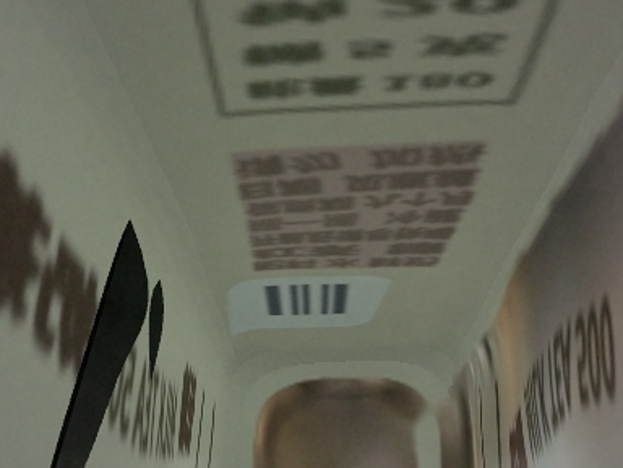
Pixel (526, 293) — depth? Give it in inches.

4.5 inches

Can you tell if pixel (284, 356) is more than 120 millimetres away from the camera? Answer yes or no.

yes

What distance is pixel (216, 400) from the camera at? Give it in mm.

172 millimetres

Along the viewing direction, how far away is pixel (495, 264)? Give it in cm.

12.1 centimetres

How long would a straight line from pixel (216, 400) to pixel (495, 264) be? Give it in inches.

3.1 inches

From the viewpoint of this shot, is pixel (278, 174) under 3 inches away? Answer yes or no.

no

